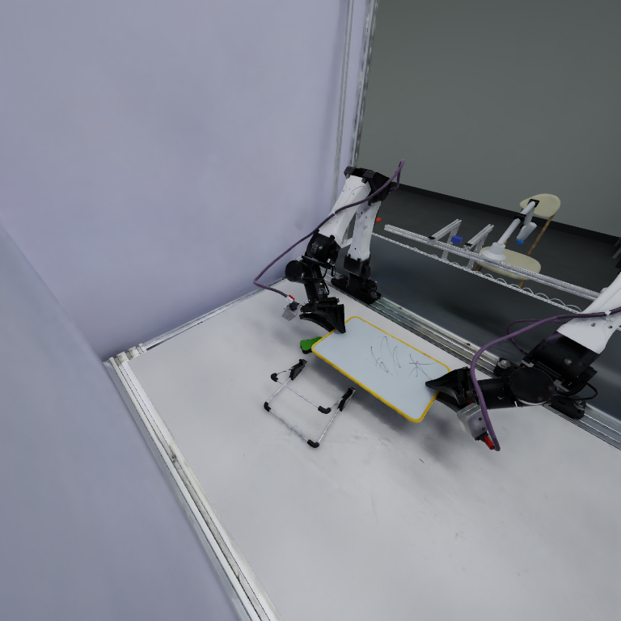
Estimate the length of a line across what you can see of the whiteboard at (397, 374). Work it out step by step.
True size ≈ 30.1 cm
Opposite edges: (328, 333), (435, 397)
Size in the image = √((435 − 328)² + (397 − 333)²) = 125 px
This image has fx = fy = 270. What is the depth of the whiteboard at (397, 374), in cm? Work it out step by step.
Depth = focal length × true size ÷ size in the image = 270 × 30.1 ÷ 125 = 65.0 cm
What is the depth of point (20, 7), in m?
0.419
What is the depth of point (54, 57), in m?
0.464
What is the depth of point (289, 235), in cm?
108.9
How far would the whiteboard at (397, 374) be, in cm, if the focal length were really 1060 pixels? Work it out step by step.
Depth = focal length × true size ÷ size in the image = 1060 × 30.1 ÷ 125 = 255.2 cm
